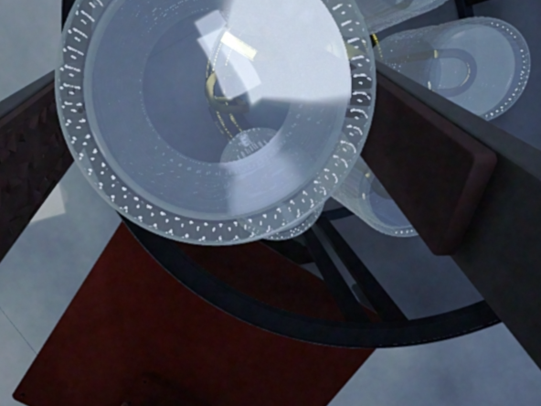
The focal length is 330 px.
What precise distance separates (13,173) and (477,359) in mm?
1368

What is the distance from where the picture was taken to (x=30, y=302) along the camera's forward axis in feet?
2.939

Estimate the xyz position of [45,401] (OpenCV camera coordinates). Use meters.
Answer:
(-0.474, 0.400, 0.696)

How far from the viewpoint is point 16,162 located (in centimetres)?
5.4

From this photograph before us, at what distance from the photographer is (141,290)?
0.638 m

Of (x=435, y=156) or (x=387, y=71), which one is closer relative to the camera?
(x=435, y=156)

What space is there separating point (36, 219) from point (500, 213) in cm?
100.9

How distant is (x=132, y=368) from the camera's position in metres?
0.697

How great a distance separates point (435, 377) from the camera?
46.60 inches

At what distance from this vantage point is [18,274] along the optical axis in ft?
2.826

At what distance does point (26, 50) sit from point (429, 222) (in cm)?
93.0

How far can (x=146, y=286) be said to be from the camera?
2.091 ft

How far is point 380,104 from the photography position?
74 millimetres

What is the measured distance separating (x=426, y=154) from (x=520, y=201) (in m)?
0.016

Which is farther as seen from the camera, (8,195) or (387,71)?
(387,71)

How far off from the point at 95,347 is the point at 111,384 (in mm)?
93

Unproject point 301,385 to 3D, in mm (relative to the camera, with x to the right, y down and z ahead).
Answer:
(48, 359, 770)

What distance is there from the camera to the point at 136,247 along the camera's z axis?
60.6cm

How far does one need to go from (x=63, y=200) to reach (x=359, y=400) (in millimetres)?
1054

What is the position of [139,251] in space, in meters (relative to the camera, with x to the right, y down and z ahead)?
(-0.251, 0.082, 0.609)
